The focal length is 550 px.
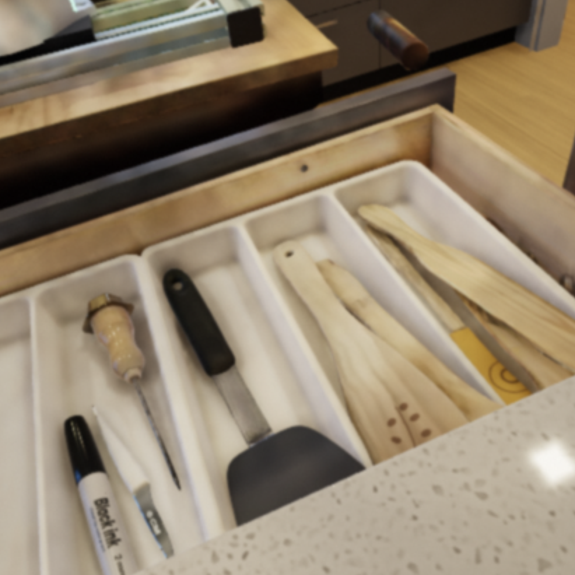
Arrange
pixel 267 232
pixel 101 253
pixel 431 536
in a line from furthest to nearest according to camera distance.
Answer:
1. pixel 267 232
2. pixel 101 253
3. pixel 431 536

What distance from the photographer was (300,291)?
471mm

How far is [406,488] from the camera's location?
0.210 m

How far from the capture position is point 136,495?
377mm

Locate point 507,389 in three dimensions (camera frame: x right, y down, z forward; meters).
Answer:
(0.152, 0.070, 0.397)

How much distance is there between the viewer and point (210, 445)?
0.392 m

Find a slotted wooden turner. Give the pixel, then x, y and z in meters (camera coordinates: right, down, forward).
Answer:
[379, 414], at (0.057, 0.079, 0.356)

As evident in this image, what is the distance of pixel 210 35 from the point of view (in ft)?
1.845

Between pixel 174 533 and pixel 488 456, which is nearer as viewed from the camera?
pixel 488 456

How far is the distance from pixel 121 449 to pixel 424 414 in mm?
213

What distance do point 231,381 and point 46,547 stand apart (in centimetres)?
16.3

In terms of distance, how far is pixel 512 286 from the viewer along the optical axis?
16.80 inches

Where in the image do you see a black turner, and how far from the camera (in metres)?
[290,458], 0.362 metres

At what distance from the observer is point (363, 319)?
1.414ft

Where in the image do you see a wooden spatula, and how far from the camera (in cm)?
[504,294], 41.8 cm

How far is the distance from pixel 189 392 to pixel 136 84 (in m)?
0.317

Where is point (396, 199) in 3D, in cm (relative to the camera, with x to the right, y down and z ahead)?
(11.1, -9.1, 56.1)

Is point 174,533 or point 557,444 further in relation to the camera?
point 174,533

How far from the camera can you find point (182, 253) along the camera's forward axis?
0.507m

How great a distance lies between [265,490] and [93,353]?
0.702 feet
